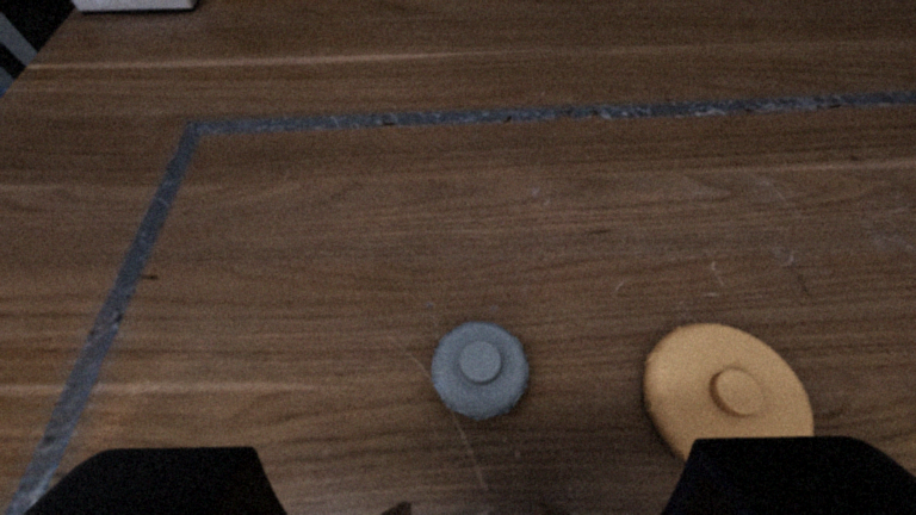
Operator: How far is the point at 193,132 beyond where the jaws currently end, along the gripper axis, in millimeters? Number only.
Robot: 301
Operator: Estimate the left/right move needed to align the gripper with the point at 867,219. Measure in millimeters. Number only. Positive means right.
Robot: 314
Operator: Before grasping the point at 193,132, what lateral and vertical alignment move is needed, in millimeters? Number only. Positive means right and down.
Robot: -257, -112
